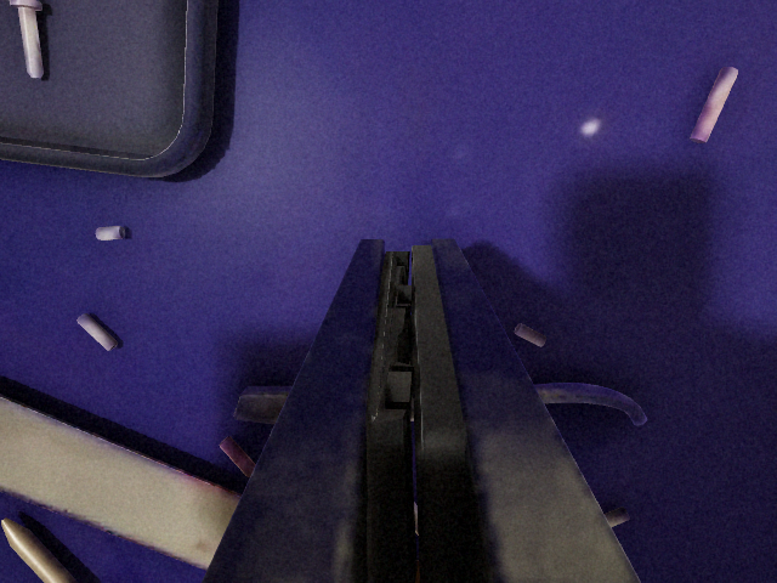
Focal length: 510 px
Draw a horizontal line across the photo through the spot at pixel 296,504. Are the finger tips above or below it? Above
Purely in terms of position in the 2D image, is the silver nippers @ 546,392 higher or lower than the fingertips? Lower
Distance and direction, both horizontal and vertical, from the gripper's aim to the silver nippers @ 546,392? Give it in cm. right: 3.0; down: 2.8
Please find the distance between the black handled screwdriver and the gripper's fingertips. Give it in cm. 11.4
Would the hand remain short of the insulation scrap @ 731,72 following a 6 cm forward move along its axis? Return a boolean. False
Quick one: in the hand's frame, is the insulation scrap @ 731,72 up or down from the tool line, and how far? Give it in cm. up: 3.5
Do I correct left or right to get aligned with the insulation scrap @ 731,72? right
